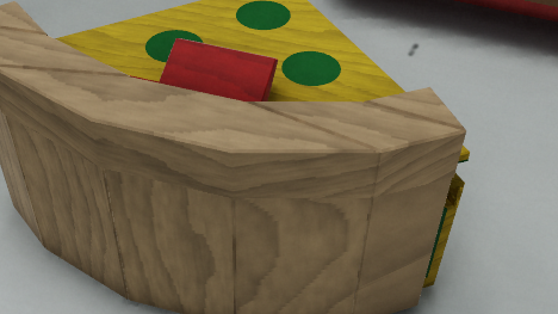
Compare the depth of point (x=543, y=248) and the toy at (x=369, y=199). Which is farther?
Depth comparison of point (x=543, y=248) and the toy at (x=369, y=199): the farther is point (x=543, y=248).
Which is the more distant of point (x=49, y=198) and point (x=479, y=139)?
When point (x=49, y=198) and point (x=479, y=139) are compared by camera distance, the farther is point (x=479, y=139).
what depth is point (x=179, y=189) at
The distance from the camera to point (x=179, y=189) is 136 mm.
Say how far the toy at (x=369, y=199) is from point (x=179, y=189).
Point (x=179, y=189) lies at a distance from the toy at (x=369, y=199) of about 32 mm.
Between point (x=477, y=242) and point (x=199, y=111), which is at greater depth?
Between point (x=477, y=242) and point (x=199, y=111), the more distant from the lens is point (x=477, y=242).
